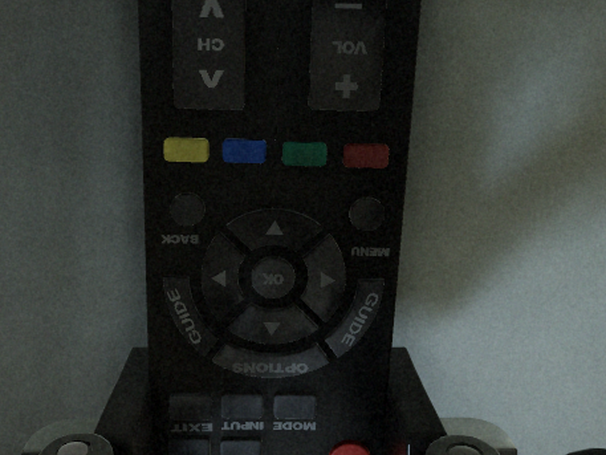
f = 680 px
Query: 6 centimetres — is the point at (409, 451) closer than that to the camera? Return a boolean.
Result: false
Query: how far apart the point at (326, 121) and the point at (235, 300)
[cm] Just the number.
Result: 3.7
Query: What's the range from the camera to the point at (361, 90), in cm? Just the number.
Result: 11.4
